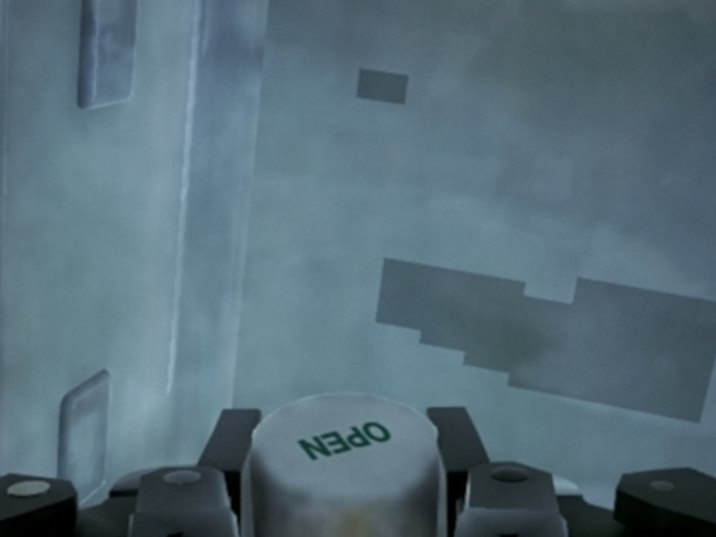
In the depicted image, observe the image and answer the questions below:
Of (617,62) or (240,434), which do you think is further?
(617,62)

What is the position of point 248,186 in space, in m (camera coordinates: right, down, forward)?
(-0.031, -0.023, 0.288)

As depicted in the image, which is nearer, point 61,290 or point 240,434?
point 240,434

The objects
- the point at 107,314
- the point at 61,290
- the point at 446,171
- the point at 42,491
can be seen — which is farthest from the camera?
the point at 446,171

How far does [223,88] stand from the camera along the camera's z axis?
279 mm

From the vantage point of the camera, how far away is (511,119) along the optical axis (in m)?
0.27

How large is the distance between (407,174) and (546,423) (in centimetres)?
8.1

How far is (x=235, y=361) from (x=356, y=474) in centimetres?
15.5

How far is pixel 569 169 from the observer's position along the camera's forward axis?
26.9 centimetres

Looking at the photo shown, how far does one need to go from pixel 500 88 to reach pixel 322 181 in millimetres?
54

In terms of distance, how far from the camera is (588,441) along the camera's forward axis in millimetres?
289

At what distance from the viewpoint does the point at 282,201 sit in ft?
0.94

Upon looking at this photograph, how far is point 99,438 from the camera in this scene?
260 mm

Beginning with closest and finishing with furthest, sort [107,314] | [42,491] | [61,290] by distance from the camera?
[42,491]
[61,290]
[107,314]

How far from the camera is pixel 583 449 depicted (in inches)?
11.43

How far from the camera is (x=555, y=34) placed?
0.853ft

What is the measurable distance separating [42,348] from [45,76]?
6.1 cm

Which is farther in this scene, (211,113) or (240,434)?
(211,113)

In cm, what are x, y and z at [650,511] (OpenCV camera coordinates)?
(3.5, 2.9, 12.5)

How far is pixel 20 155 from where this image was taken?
206mm

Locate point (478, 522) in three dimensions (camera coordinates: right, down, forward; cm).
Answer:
(1.3, 2.7, 11.0)

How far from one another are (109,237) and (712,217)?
15.3 cm

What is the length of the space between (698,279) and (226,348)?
13.4cm
